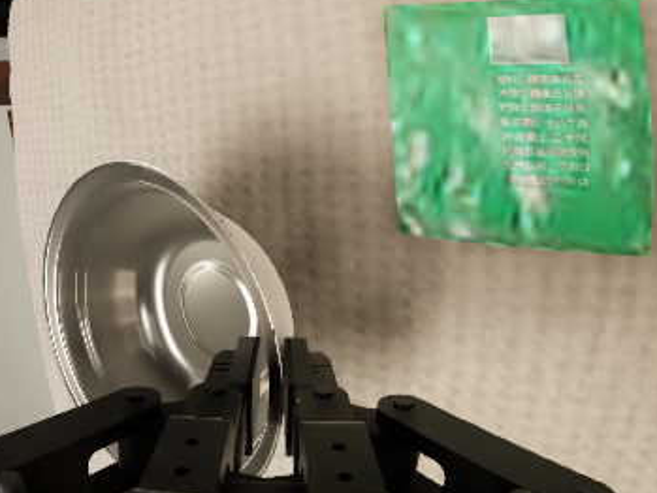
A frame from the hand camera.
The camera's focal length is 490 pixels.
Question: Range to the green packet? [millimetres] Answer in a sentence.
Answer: Seen from the camera, the green packet lies at a depth of 157 mm.

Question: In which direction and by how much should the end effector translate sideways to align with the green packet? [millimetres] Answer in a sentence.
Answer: The arm's lateral step to align the jaws with the green packet is 71 mm right.

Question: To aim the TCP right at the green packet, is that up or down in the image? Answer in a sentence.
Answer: In the camera picture, the jaws need to travel toward the green packet by going up.

